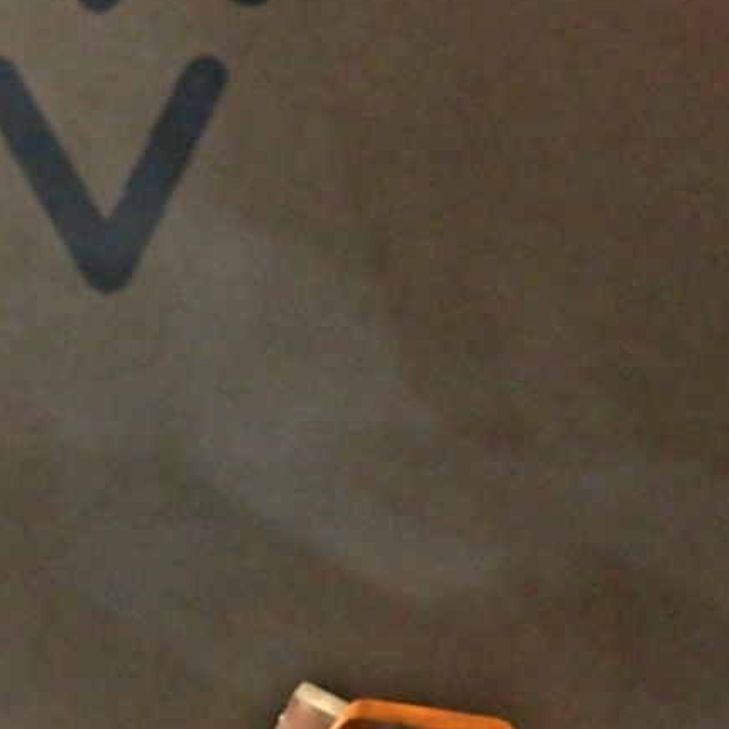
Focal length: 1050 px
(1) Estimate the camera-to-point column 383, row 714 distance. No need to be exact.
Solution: 17 cm
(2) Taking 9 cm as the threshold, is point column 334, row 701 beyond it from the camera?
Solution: yes
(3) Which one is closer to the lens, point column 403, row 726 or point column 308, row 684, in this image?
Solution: point column 403, row 726
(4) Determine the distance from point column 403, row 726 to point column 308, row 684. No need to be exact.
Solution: 3 cm
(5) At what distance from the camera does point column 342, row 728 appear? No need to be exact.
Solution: 17 cm
